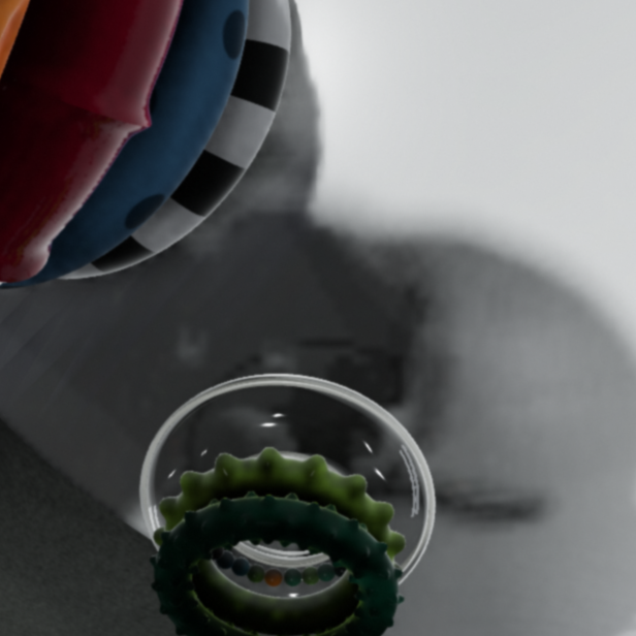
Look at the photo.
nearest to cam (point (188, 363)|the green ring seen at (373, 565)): The green ring seen at (373, 565)
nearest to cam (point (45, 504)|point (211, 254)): Point (211, 254)
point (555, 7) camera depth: 10.0 centimetres
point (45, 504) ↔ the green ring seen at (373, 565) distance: 179.2 centimetres
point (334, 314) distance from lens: 12.7 centimetres
